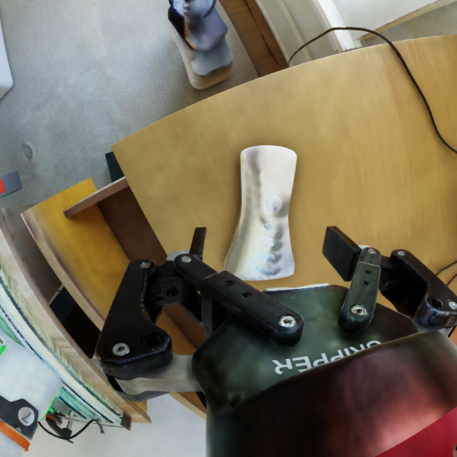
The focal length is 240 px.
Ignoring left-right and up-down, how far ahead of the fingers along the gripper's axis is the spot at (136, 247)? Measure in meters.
approx. 0.260 meters
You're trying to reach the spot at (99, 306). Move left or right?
left
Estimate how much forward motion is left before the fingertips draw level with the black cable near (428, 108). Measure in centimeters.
approx. 4.4 centimeters
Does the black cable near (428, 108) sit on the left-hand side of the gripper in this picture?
no
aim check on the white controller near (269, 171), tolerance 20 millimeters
no
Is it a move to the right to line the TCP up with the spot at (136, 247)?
no
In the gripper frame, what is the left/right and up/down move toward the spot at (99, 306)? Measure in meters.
left by 0.215 meters; down by 0.175 meters
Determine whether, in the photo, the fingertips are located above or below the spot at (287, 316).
above
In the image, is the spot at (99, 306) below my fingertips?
yes
